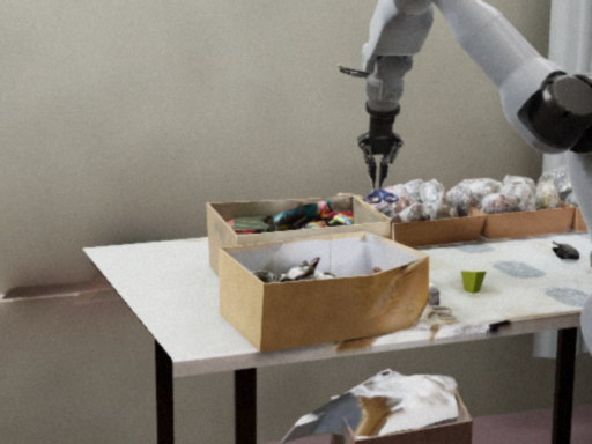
How far is point (471, 23) from me, looking through this camera, in m? Reply in plain English.
=> Approximately 2.23m.
The blue handled scissors at (382, 194) is how far from the camera, in m? Reply in plain English.
=> Somewhere near 2.75m.
Check: point (567, 185) nearer than 2m to camera? True or false?
=> False
Hey, which is nearer the camera, point (286, 228) or point (510, 53)? Reply in plain English.
=> The closer one is point (510, 53).
